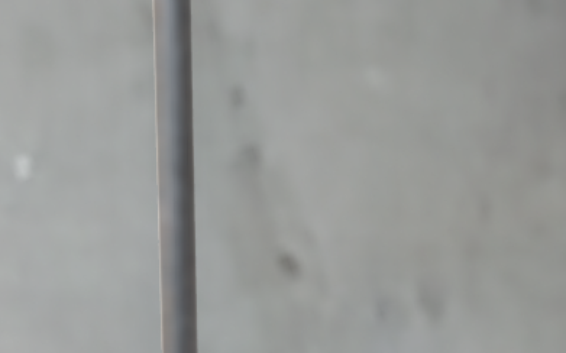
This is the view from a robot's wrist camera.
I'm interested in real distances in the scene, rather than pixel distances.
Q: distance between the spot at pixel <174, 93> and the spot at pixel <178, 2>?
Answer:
~1.5 centimetres
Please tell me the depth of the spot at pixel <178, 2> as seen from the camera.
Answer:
~14.5 centimetres
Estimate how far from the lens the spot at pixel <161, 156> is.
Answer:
~14.8 centimetres
